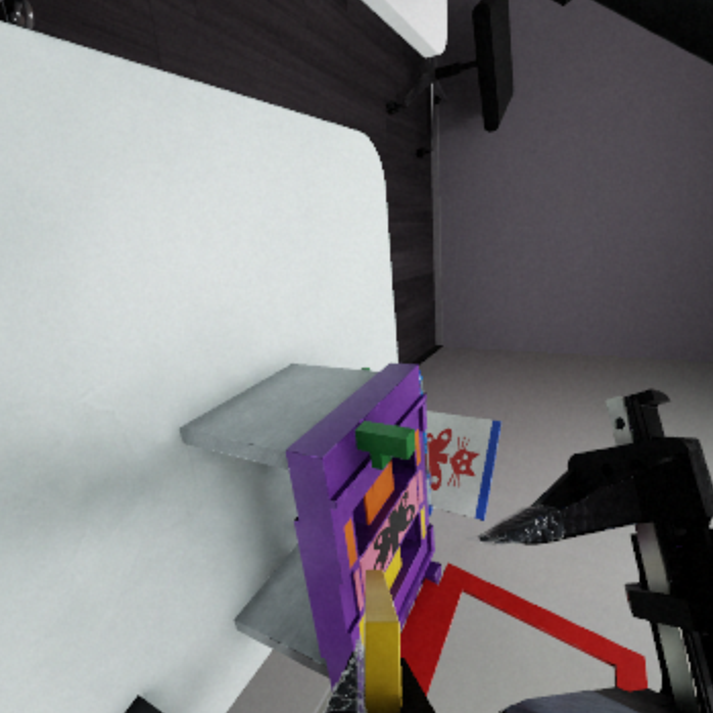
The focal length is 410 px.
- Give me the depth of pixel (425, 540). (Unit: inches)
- roughly 13.9 inches
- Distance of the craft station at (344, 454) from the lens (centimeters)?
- roughly 22.1 centimeters
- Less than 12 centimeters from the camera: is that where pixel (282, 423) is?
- no
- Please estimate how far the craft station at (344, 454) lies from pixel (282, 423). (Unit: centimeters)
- roughly 5.4 centimeters
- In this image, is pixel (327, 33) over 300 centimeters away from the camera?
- no
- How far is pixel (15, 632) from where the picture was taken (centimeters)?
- roughly 19.9 centimeters
